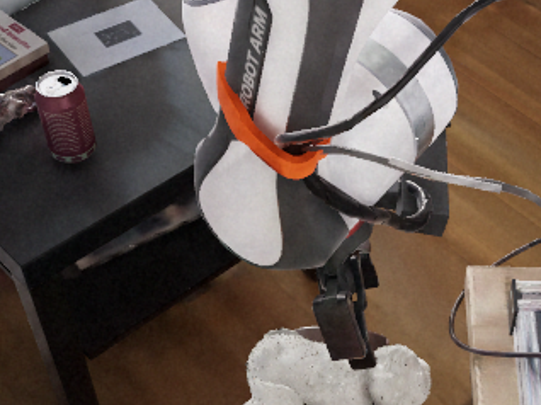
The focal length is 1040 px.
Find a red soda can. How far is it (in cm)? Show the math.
Pixel: (55, 116)
Endpoints: (52, 71), (78, 161)
Apparent span = √((78 − 52)² + (161 − 71)²) = 94 px
True span ≈ 12.8 cm
Distance = focal length × true span ÷ apparent span = 1040 × 12.8 ÷ 94 = 141.6 cm
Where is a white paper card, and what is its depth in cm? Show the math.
Pixel: (114, 38)
Endpoints: (64, 54), (166, 16)
Apparent span = √((166 − 64)² + (54 − 16)²) = 109 px
True span ≈ 17.7 cm
Distance = focal length × true span ÷ apparent span = 1040 × 17.7 ÷ 109 = 168.9 cm
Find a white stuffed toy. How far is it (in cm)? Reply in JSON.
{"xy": [278, 382], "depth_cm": 93.6}
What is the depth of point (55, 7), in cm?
170.4
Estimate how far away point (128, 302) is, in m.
1.641
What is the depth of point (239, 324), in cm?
187.4
